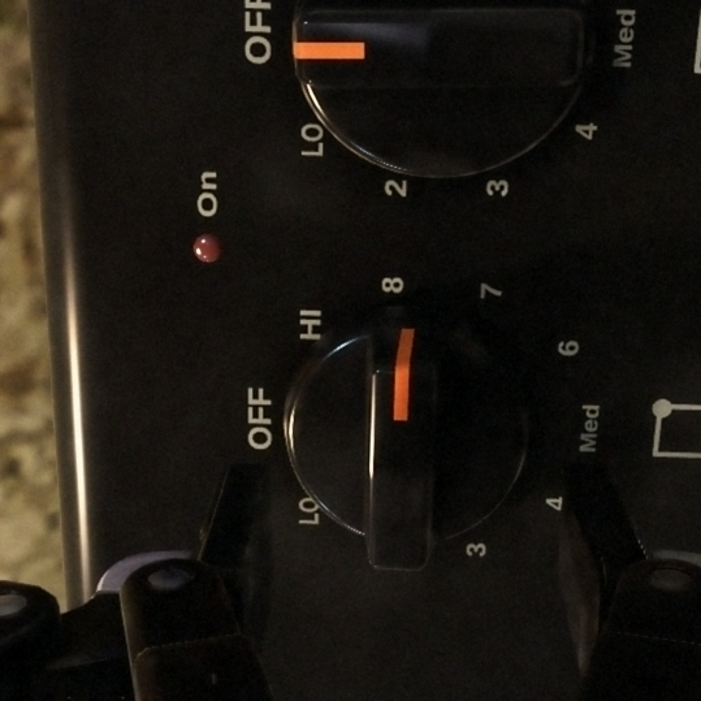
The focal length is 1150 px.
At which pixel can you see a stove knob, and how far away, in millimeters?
[477, 74], 179 millimeters

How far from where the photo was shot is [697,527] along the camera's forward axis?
0.229m

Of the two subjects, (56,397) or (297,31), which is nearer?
(297,31)

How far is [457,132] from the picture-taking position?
198 mm

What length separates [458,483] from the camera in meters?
0.215

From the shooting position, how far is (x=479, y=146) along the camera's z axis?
198mm

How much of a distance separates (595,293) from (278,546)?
81 millimetres

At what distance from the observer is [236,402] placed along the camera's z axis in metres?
0.225

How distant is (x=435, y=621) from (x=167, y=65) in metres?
0.121

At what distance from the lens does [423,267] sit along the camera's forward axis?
216mm

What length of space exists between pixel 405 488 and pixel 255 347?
1.72 inches

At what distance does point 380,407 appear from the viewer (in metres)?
0.195

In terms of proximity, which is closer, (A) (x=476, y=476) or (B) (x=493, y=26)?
(B) (x=493, y=26)

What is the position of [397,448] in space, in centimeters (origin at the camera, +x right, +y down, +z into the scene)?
(0.8, 1.7, 19.6)

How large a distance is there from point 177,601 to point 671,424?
4.90 inches

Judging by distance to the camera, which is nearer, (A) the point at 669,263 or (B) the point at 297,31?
(B) the point at 297,31

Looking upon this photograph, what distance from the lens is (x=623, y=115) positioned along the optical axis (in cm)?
20.7

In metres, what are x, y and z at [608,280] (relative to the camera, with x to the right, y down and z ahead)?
(0.049, -0.013, 0.216)
